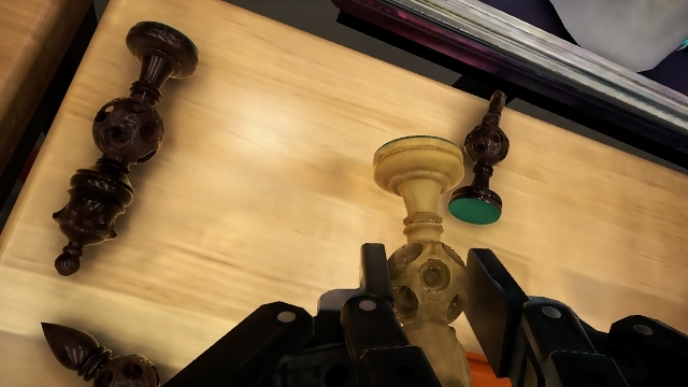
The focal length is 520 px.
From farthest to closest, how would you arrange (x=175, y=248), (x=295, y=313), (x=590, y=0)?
(x=590, y=0) → (x=175, y=248) → (x=295, y=313)

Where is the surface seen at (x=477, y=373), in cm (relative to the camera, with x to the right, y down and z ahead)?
(6.8, 9.2, 26.7)

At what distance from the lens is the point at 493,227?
0.32m

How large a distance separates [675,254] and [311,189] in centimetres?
25.8

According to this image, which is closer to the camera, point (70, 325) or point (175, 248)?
point (70, 325)

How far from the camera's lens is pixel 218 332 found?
0.25 m

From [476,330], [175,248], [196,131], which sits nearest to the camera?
[476,330]

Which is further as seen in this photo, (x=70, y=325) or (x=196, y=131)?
(x=196, y=131)

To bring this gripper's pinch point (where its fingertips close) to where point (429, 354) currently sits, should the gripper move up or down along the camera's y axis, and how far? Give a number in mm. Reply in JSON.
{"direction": "down", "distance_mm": 19}

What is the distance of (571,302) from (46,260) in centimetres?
28.9

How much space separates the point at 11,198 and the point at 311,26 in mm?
869

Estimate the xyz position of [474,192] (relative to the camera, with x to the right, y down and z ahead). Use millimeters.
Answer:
(72, 0, 289)

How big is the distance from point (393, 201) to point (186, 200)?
0.12 m

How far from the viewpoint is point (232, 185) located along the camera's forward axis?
0.28 meters

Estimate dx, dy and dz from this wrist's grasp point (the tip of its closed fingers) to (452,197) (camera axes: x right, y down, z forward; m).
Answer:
(0.036, -0.023, 0.132)

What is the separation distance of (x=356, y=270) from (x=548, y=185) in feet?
0.48

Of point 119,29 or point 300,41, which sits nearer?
point 119,29

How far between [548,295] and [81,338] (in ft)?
0.83

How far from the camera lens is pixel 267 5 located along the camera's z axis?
1461 mm

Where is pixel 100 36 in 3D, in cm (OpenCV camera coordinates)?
(-13.0, -8.4, 28.0)

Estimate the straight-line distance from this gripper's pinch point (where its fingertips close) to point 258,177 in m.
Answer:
0.14

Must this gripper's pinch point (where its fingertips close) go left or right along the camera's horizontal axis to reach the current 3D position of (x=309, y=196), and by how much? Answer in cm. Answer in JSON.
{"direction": "left", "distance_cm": 4.5}

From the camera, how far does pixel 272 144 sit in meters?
0.29

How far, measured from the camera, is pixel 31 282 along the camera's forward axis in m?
0.23

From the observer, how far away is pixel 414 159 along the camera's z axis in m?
0.16

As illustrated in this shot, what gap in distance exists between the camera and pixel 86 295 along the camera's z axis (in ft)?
0.79

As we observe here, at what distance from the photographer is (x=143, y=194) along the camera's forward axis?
10.31 inches
